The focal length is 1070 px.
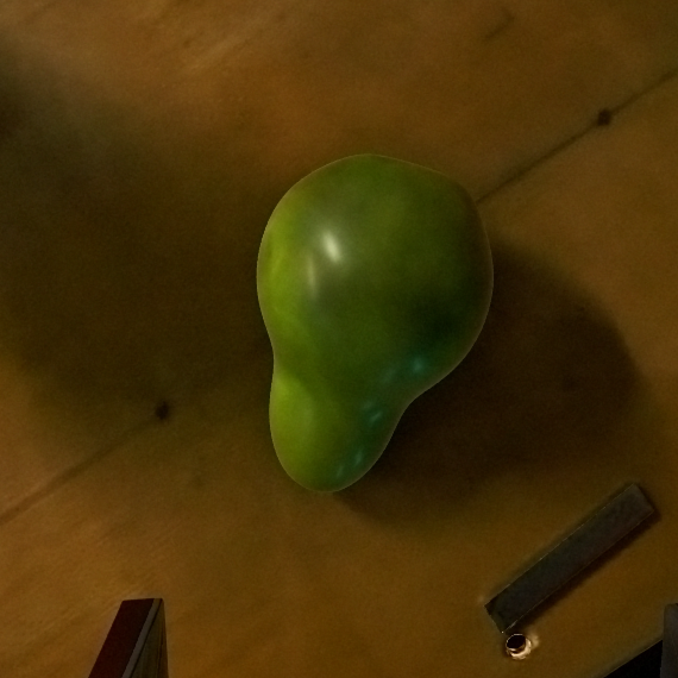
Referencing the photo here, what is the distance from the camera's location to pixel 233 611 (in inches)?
12.71

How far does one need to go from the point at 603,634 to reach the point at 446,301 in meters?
0.129

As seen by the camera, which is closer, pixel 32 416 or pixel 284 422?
pixel 284 422

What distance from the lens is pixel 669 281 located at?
324 mm

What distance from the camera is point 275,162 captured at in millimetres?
321

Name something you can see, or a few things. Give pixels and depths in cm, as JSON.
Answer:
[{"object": "small flat strip", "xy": [631, 515], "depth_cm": 32.1}, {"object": "green avocado", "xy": [368, 262], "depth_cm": 26.0}]

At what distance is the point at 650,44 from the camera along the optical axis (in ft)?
1.059

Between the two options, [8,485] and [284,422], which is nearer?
[284,422]

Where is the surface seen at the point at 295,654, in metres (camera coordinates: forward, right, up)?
(0.323, -0.013, -0.097)

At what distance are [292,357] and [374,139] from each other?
0.080m

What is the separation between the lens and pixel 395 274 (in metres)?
0.260

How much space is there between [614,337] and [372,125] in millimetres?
97

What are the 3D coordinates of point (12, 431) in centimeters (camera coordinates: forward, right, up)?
(32.1, -9.9, -2.8)

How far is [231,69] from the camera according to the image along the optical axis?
32.1cm

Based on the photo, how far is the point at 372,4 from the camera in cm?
32.1

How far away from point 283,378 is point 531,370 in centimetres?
8.1

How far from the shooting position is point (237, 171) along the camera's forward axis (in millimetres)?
321

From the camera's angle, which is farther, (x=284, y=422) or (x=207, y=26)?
(x=207, y=26)
